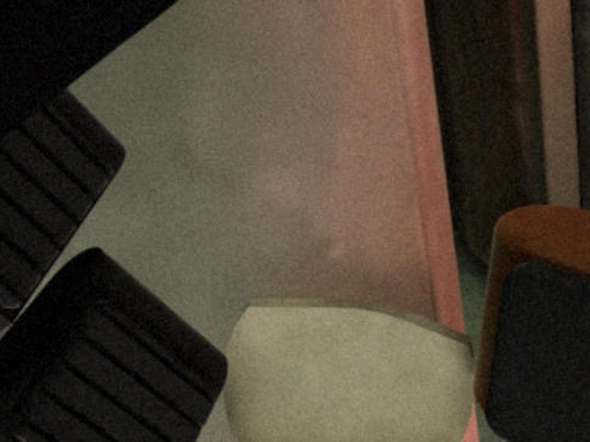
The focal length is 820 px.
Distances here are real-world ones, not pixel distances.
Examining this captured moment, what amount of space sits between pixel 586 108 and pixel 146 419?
0.46 meters

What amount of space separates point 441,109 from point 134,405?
0.72 m

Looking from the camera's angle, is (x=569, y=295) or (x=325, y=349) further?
(x=325, y=349)

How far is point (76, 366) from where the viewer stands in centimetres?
8.9

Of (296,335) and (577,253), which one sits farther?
(296,335)

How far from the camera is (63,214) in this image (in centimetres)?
8.6

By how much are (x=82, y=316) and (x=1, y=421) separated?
0.56 inches

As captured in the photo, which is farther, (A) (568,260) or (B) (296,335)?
(B) (296,335)

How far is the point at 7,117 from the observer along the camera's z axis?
0.02 meters

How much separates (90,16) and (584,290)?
0.07 meters

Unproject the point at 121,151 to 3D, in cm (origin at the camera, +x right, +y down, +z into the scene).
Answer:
(-2.1, -0.8, 9.6)

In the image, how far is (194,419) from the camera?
9.9 centimetres

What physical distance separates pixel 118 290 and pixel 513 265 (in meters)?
0.04

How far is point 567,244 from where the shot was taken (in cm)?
9.0

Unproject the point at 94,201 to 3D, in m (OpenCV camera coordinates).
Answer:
(-0.023, -0.002, 0.092)

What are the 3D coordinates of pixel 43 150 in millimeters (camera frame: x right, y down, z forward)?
(-27, -8, 86)

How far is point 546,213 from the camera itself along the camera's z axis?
9.8 centimetres

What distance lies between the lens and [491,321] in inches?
3.83

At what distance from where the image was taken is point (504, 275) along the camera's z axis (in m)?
0.09

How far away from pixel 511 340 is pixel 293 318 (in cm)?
2.9

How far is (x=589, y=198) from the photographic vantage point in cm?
52.3
